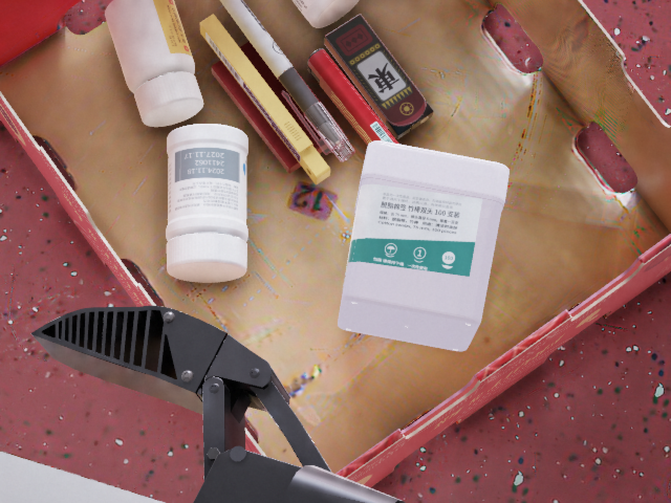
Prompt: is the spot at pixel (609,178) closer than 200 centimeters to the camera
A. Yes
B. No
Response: A

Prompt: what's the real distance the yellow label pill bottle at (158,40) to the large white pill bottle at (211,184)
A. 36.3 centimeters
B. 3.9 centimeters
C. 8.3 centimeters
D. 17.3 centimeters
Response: C

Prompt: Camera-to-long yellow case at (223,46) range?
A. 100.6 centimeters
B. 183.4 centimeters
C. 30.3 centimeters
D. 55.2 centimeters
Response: A

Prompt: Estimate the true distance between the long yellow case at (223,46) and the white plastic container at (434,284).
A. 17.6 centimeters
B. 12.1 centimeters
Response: A

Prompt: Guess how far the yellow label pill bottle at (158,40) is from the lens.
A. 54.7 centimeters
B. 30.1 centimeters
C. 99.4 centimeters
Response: C

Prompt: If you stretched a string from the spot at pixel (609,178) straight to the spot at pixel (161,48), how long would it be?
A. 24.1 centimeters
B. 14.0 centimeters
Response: A

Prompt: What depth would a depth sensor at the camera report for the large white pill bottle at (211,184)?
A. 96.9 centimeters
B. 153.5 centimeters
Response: A

